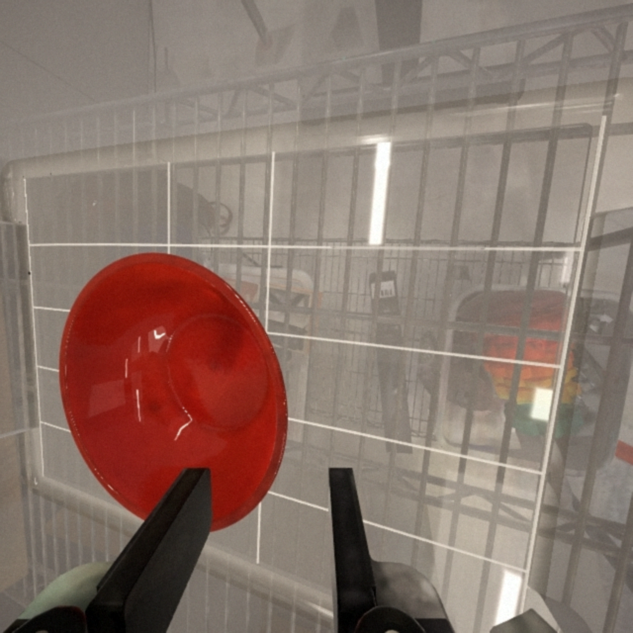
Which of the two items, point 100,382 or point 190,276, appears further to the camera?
point 100,382

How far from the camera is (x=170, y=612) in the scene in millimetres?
61

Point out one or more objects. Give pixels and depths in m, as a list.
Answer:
- red bowl (178, 339): 0.207 m

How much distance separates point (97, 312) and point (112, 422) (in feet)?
0.260

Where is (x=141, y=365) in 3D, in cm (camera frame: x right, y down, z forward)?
(-13.3, 3.7, 20.3)

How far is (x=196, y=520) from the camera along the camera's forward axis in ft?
0.244

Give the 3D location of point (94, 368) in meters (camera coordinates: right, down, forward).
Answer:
(-0.153, 0.036, 0.184)

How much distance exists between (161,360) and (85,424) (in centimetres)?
5.9

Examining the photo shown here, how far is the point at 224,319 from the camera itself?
7.58 inches

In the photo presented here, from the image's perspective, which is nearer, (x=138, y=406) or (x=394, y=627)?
(x=394, y=627)

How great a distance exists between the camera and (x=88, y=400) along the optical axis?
18.2 cm

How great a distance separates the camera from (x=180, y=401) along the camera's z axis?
0.691 feet

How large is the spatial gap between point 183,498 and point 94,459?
157 mm

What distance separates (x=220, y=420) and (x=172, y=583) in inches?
5.75

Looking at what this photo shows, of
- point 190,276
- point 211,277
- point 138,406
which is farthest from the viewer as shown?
point 138,406

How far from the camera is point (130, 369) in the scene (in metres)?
0.199

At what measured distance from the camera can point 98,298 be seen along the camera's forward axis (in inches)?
6.49

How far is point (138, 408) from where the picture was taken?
0.655ft
